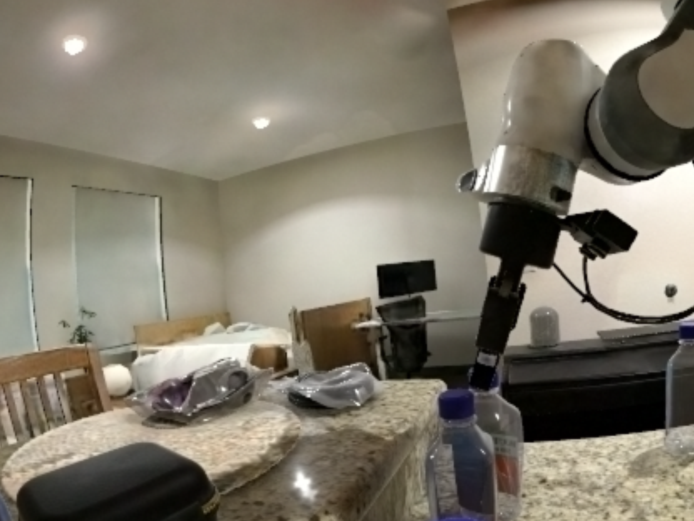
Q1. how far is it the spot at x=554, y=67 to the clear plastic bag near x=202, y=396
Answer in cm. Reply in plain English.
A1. Looks like 55.4 cm.

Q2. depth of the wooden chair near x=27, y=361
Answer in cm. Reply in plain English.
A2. It's 69.2 cm away.

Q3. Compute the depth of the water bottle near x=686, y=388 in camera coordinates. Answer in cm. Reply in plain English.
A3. The camera is 35.9 cm from the water bottle near x=686, y=388.

